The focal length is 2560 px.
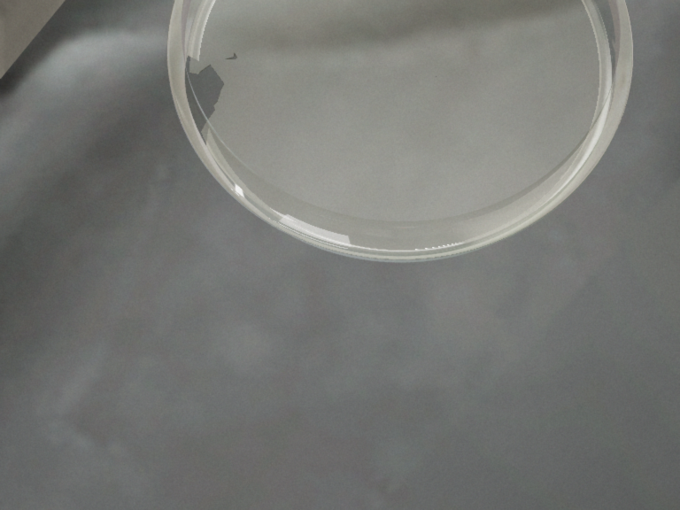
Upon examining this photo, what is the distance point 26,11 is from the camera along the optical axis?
0.107m

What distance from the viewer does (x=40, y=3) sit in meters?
0.108

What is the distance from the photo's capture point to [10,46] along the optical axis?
10.7 centimetres

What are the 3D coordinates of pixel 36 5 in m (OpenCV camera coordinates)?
(-0.013, -0.011, 0.108)

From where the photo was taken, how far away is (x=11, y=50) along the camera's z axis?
0.108 meters

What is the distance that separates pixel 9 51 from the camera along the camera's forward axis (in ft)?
0.352

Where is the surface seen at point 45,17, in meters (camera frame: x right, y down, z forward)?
(-0.013, -0.010, 0.110)

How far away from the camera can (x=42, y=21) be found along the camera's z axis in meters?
0.110

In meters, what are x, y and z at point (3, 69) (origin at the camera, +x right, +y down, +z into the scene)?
(-0.014, -0.008, 0.108)

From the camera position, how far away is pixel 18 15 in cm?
10.6

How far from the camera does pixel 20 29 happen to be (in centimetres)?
10.7

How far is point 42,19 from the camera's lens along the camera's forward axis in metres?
0.110
